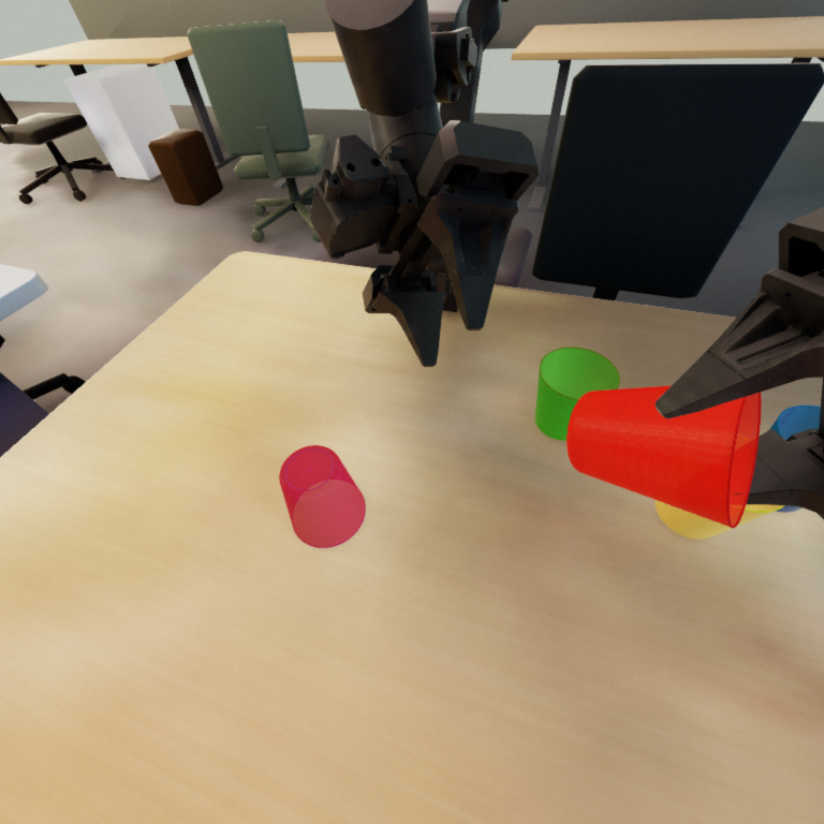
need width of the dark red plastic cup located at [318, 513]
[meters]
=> 0.067
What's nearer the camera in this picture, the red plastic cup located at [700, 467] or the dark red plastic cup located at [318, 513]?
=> red plastic cup
